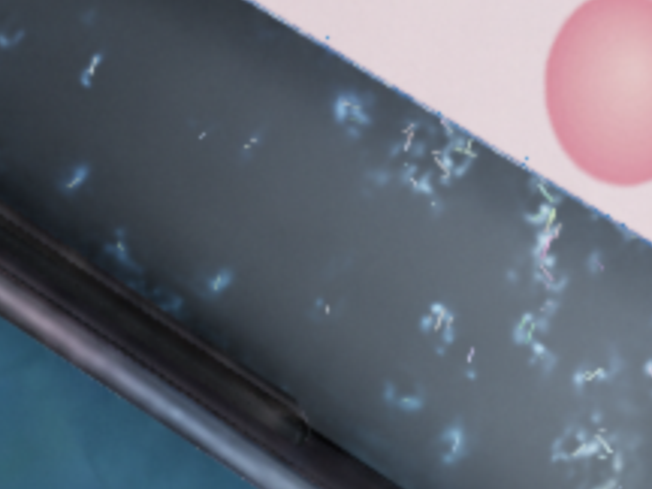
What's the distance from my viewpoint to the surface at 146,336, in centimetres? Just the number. 29.0
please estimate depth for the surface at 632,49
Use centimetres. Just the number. 26.2
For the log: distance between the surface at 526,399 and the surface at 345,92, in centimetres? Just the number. 5.8
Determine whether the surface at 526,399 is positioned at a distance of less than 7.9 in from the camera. no
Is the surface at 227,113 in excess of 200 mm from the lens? yes
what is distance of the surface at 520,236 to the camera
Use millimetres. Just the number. 310
